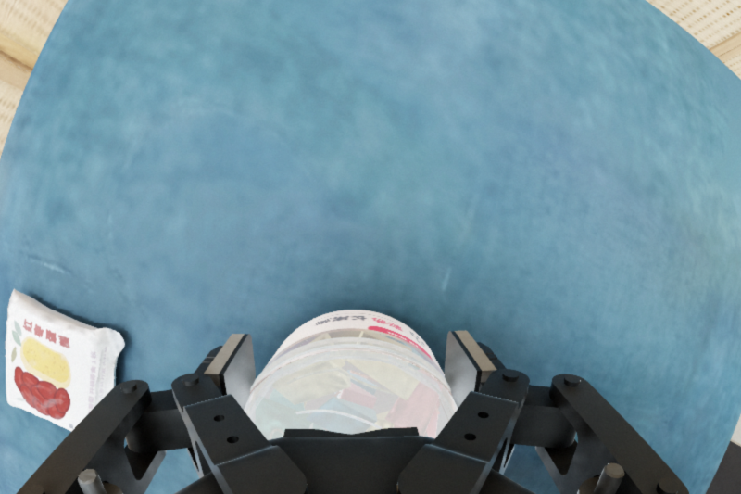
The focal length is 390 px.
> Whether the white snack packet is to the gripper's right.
No
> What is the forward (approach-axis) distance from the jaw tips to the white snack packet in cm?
3.6 cm
